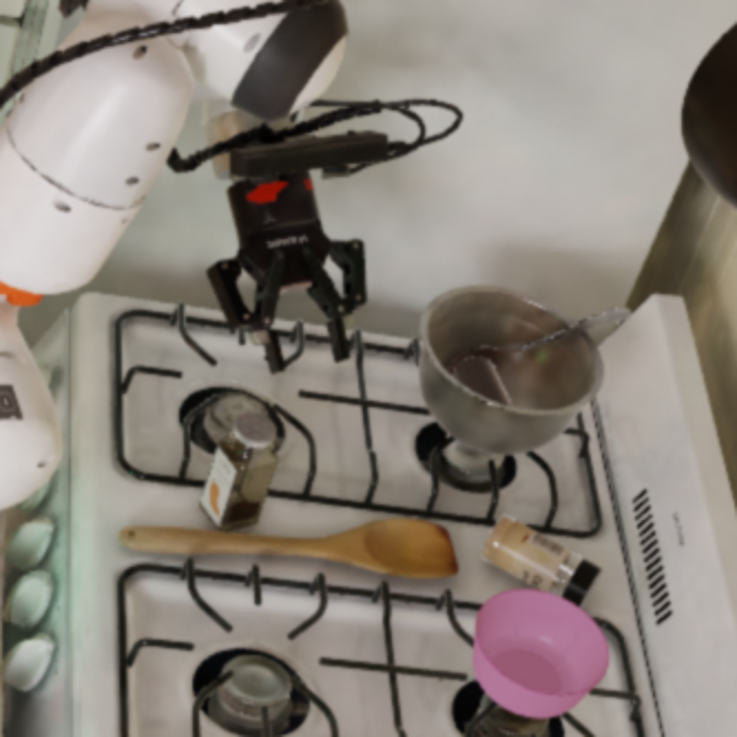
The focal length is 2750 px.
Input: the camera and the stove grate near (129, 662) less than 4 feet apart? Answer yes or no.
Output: No.
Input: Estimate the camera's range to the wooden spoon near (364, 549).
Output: The camera is separated from the wooden spoon near (364, 549) by 8.0 feet.
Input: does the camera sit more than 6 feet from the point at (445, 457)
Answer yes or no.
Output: Yes.
